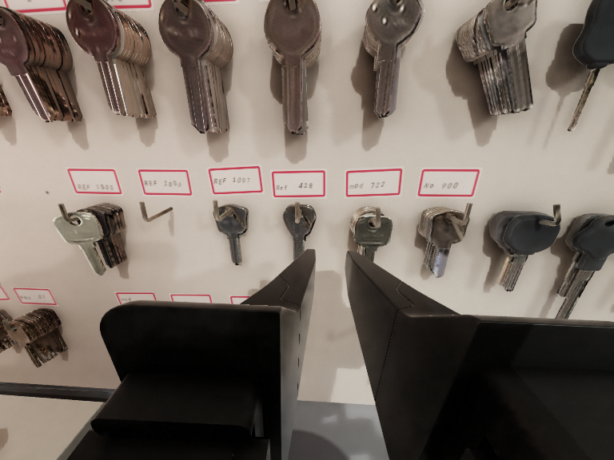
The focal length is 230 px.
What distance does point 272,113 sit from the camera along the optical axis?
133mm

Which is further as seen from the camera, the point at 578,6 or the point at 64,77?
the point at 64,77

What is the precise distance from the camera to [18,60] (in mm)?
111

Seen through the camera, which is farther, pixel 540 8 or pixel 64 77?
pixel 64 77

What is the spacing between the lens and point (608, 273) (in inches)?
6.16

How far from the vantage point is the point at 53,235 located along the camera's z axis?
0.174 meters

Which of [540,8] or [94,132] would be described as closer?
[540,8]

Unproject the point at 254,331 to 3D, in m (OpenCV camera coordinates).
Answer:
(-0.008, 0.016, 0.035)

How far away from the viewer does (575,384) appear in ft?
0.112

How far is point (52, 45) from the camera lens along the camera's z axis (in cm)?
11.8

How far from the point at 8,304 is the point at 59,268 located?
0.078m

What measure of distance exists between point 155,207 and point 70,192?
0.061 m

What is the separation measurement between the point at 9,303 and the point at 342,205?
308 millimetres

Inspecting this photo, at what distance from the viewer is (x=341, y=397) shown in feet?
0.728

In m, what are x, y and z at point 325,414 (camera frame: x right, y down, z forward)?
(0.022, 0.215, 0.262)

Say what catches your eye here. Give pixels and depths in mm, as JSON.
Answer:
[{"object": "silver keys", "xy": [225, 56], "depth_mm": 117}, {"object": "black key", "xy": [599, 243], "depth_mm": 135}]

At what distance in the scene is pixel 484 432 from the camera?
36 millimetres

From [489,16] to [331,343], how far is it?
0.221 metres
